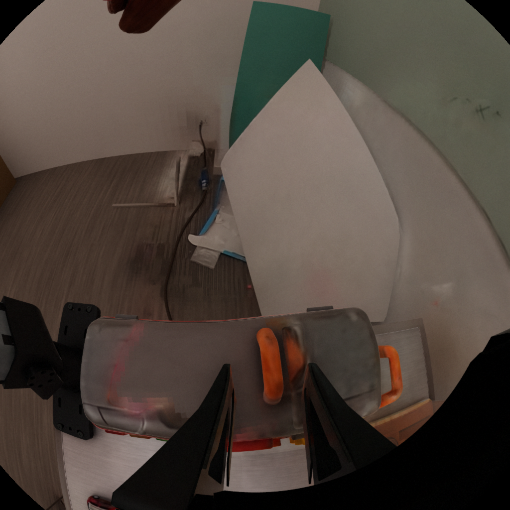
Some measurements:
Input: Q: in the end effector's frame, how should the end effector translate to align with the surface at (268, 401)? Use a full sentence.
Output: Aligning the claw with the surface at (268, 401) in the gripper frame takes 0.003 m right and 0.052 m down.
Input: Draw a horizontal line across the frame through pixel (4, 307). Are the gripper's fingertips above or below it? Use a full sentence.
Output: The gripper's fingertips appear below pixel (4, 307) in the frame.
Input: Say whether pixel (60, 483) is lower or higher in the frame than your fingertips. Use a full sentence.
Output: In the frame, pixel (60, 483) appears lower than the fingertips.
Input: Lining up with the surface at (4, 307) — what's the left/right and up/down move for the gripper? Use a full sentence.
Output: To point right at the surface at (4, 307), I need to shift 0.238 m left and 0.004 m up.
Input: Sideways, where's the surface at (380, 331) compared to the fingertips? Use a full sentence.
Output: The left/right gap between the gripper fingers and the surface at (380, 331) measures 0.188 m right.
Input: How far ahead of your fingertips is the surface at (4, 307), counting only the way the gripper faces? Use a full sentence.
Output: The remaining forward travel before the fingers are even with the surface at (4, 307) is 0.014 m.
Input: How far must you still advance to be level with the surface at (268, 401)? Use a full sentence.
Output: Measured along the approach axis, the fingertips are short of the surface at (268, 401) by 0.010 m.
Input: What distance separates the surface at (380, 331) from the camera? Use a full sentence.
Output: The surface at (380, 331) appears at a camera distance of 0.303 m.
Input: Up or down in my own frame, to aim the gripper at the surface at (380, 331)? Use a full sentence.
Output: In the end effector's frame, the vertical direction toward the surface at (380, 331) is down.
